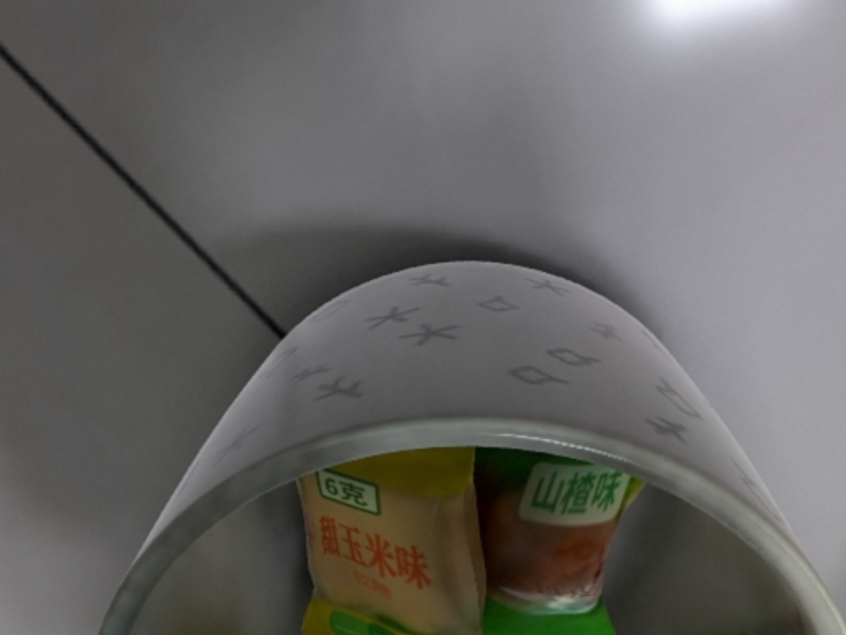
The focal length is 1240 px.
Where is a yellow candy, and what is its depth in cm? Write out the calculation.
Pixel: (367, 629)
Edge pixels: (312, 579), (485, 575)
Size in pixels = √((485 − 312)² + (579 − 575)²) = 173 px
True size ≈ 2.5 cm
Depth = focal length × true size / size in pixels = 1240 × 2.5 / 173 = 17.9 cm
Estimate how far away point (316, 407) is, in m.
0.126
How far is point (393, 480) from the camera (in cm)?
16.1
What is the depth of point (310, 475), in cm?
16.7
